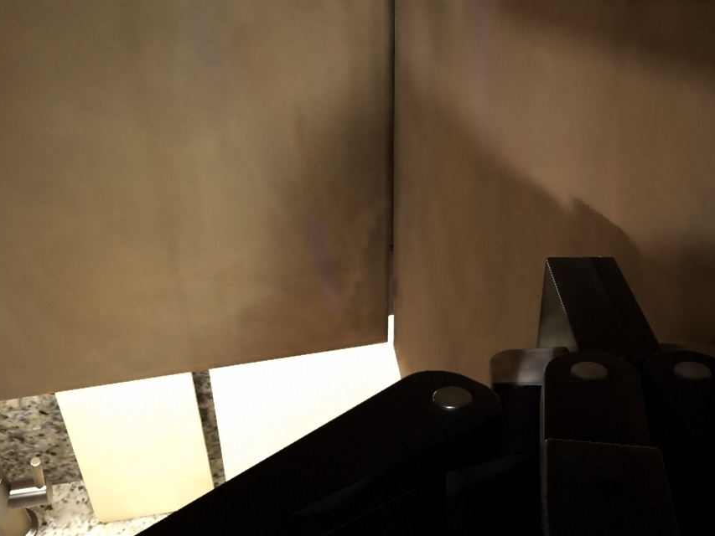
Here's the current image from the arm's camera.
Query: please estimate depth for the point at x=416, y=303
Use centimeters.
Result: 46.1 cm.
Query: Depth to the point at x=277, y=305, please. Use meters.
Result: 0.539 m.
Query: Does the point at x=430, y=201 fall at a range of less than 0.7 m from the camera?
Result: Yes.
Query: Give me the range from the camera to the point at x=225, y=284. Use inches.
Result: 20.5 in.
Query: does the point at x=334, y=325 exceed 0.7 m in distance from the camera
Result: No.
